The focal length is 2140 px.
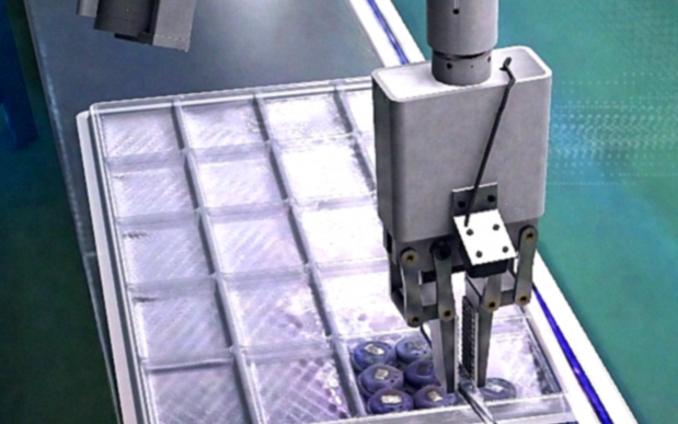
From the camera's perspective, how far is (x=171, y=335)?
4.765 ft

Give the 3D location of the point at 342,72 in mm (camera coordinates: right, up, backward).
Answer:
(3, 120, -1839)

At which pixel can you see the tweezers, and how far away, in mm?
[469, 385], 1309 mm

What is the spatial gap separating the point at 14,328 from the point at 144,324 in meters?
1.57

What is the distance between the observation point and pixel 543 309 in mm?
1512

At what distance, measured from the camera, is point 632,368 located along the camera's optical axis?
144.1 centimetres

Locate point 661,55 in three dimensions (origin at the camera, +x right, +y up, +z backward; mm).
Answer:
(280, 136, -1861)

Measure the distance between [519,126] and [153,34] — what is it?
25.8 centimetres

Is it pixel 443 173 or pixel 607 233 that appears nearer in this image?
pixel 443 173

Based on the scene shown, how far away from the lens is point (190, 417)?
136.8cm

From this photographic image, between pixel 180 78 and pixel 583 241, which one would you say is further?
pixel 180 78

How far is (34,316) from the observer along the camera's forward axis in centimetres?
303.0

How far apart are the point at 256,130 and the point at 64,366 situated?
4.185 ft

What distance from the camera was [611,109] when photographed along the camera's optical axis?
1774 mm

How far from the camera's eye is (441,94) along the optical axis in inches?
47.06

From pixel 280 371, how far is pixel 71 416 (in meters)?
1.45

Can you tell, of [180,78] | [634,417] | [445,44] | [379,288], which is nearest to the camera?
[445,44]

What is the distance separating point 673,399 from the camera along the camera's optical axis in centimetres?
140.9
